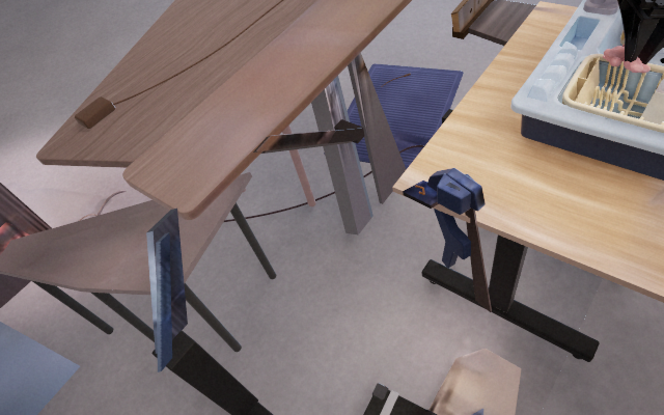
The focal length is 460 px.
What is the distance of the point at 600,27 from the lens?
0.764m

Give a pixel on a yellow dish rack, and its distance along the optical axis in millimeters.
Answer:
(581, 98), 677 millimeters

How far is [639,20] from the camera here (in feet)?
1.975

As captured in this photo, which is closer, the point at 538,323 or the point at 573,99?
the point at 573,99

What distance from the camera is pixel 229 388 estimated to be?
110.4 cm

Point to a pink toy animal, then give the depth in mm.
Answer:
[616, 53], 651 mm

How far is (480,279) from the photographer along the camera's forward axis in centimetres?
77.2

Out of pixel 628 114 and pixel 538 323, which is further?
pixel 538 323

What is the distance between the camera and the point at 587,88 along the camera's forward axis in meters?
0.691

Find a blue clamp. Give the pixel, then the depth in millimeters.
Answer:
[433, 193], 709 millimeters

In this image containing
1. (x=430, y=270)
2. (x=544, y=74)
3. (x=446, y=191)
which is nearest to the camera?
(x=446, y=191)

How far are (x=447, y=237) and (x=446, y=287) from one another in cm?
61.6

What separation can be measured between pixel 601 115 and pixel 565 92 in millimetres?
61

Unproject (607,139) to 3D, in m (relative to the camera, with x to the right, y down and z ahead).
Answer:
(0.397, -0.098, 0.658)

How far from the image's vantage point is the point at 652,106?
2.153 ft

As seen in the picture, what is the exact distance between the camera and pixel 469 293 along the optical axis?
1.285m

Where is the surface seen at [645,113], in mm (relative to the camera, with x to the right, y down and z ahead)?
(460, -138, 669)

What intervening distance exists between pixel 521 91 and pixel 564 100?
6.4 cm

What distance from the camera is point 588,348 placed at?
1138 millimetres

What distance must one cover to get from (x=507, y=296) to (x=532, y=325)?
12.1 cm
